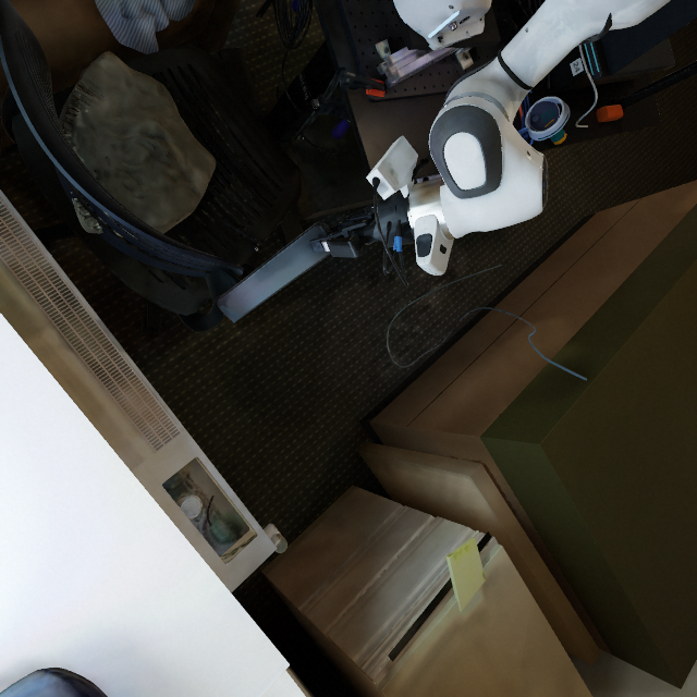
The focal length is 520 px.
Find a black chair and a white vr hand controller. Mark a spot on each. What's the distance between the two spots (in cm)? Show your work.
Black chair: pixel (167, 273), depth ≈ 113.3 cm
White vr hand controller: pixel (541, 121), depth ≈ 120.5 cm
Gap across the image ≈ 91.1 cm
Depth gap = 120.5 - 113.3 = 7.2 cm
Total distance = √(gap across the image² + depth gap²) = √(91.1² + 7.2²) = 91.4 cm
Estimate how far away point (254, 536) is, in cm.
100.2
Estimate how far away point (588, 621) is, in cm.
138.9
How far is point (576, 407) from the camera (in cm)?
113.4
